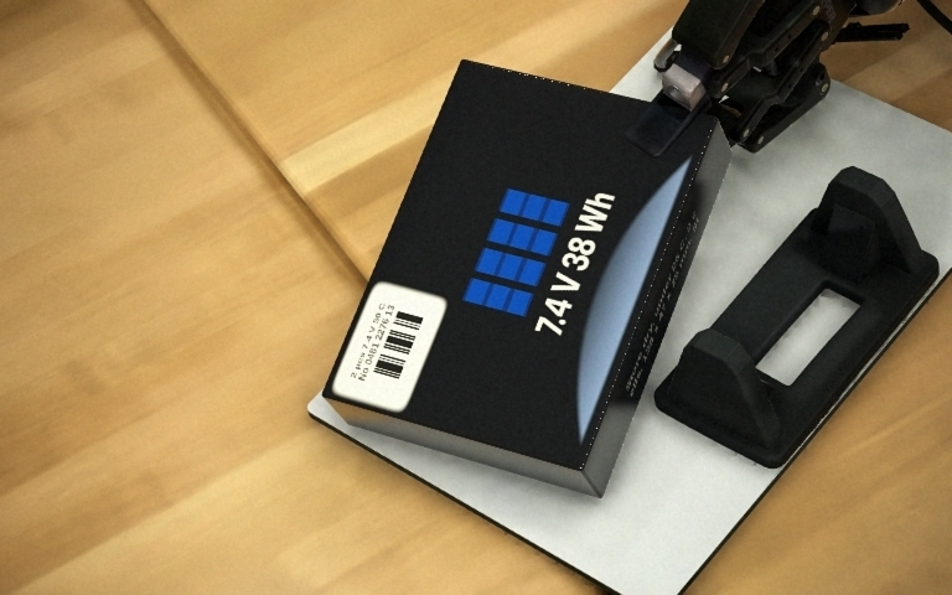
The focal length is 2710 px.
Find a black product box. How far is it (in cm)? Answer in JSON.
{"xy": [555, 305], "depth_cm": 118.6}
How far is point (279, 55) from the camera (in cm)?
140.3
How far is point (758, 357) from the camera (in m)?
1.219
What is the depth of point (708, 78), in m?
1.199
